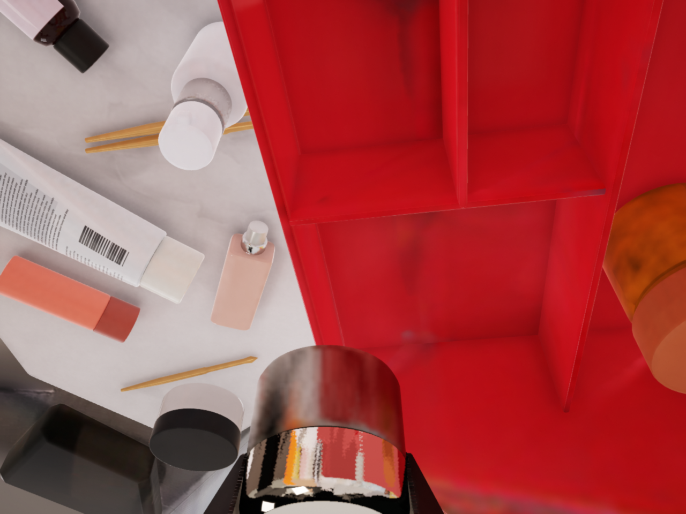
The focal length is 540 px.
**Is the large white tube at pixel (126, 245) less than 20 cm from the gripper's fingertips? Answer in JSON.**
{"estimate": false}

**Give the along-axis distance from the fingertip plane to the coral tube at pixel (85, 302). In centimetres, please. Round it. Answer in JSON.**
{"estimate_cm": 25}

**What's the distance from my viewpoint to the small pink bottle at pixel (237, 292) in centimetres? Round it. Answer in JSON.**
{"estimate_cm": 40}

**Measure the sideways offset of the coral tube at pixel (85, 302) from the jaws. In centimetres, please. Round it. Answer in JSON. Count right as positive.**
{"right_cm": -19}

